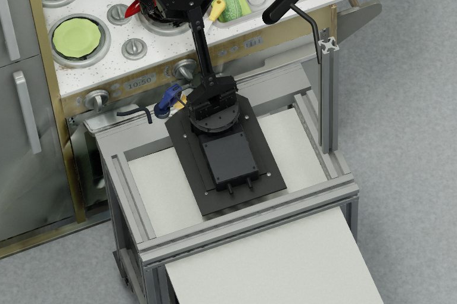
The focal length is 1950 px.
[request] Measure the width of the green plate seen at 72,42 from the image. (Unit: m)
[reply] Something like 0.10 metres.
